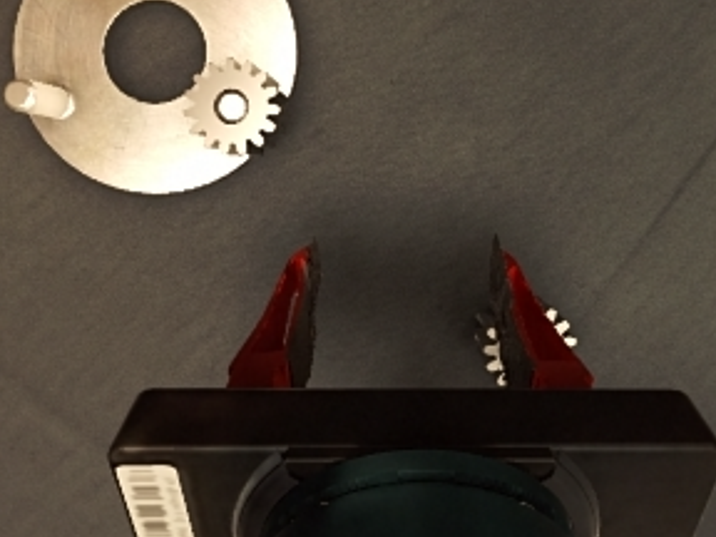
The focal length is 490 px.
Let me know the depth of the silver gear at (x=259, y=130). Measure in millimeters.
209

i need the depth for the spot at (x=642, y=130)
Measure in millimeters.
229

What distance separates the spot at (x=254, y=182) from the camera, in millimeters?
246

For this image, determine the depth of the spot at (x=655, y=481). Measure in millimeters.
95

farther from camera: the spot at (x=55, y=252) or the spot at (x=620, y=525)?
spot at (x=55, y=252)

What is the depth value of the spot at (x=354, y=142), in millimeters?
239

